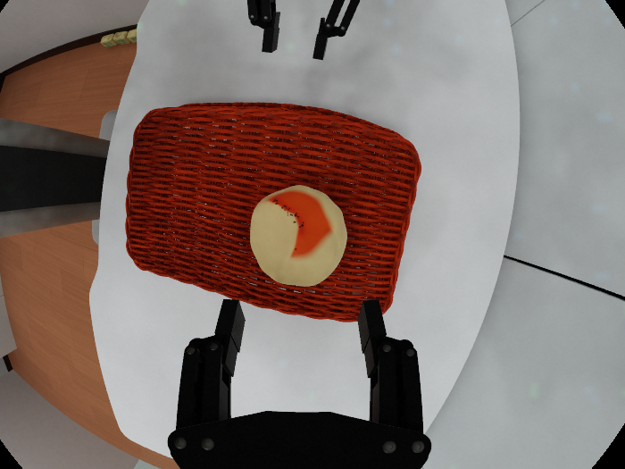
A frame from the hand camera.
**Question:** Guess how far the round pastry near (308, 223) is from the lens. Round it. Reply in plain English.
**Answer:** From the lens, the round pastry near (308, 223) is about 13 cm away.

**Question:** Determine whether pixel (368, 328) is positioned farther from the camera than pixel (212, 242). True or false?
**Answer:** false

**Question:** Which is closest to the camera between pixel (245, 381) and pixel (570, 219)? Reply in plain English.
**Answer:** Between pixel (245, 381) and pixel (570, 219), the one closer to the camera is pixel (570, 219).

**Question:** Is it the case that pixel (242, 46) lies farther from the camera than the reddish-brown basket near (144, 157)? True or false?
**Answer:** true

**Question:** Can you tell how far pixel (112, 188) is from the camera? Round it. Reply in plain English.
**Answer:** The z-distance from the camera to pixel (112, 188) is 26 cm.

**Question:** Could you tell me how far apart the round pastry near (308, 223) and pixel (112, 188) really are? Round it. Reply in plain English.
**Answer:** The Euclidean distance from the round pastry near (308, 223) to pixel (112, 188) measures 29 cm.

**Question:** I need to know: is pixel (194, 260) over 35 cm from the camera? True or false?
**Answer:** false

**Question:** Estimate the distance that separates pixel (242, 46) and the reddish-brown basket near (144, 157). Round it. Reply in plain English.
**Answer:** As the crow flies, pixel (242, 46) to the reddish-brown basket near (144, 157) is 19 cm.

